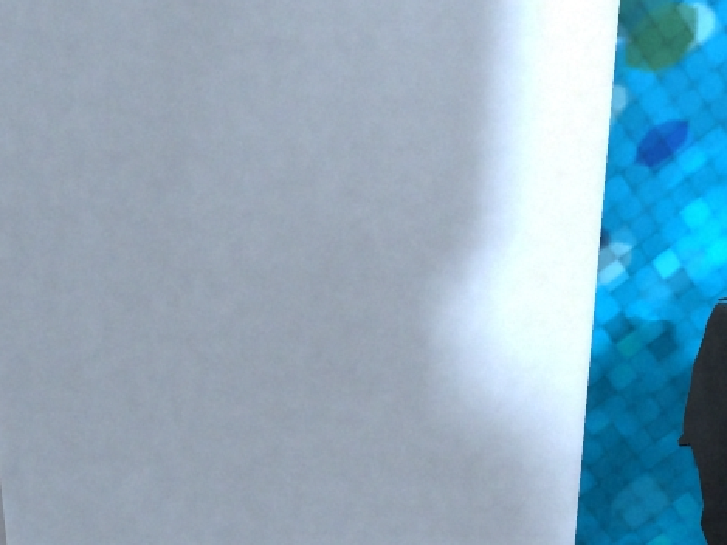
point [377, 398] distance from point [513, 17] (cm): 3.6
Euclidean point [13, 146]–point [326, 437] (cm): 3.9
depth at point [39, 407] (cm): 8.3
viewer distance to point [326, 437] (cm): 8.6
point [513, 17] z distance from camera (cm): 7.9
